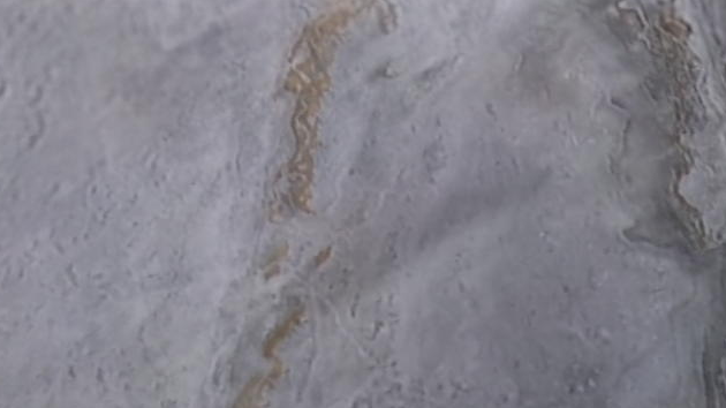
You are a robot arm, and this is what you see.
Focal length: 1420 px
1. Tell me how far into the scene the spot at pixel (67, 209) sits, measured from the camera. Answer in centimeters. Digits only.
30.3
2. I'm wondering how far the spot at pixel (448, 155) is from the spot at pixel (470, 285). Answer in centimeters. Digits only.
3.0
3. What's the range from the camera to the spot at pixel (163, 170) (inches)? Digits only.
12.0
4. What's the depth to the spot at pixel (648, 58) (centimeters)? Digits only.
31.1
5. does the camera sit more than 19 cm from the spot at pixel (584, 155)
Yes.
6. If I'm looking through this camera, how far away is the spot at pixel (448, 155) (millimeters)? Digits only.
304
